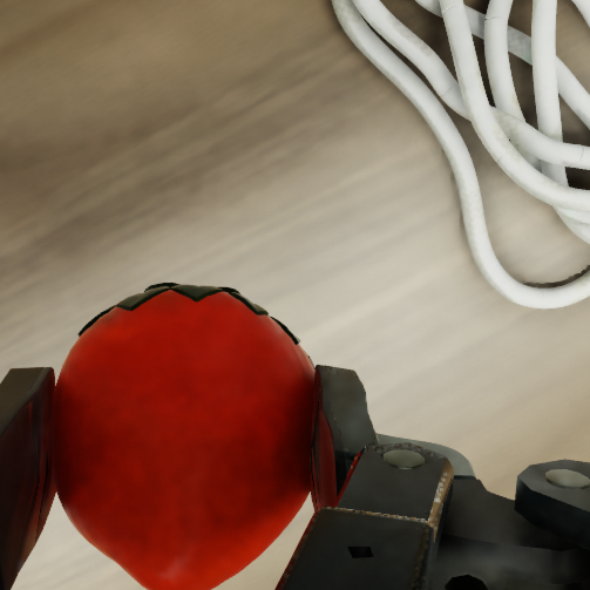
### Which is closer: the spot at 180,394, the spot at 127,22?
spot at 180,394

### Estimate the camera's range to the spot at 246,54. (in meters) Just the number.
0.285

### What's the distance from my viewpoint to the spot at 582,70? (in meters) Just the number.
0.289

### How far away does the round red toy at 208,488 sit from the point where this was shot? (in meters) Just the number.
0.144

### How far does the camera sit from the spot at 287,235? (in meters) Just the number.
0.297

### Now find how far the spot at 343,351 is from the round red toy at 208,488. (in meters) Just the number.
0.165

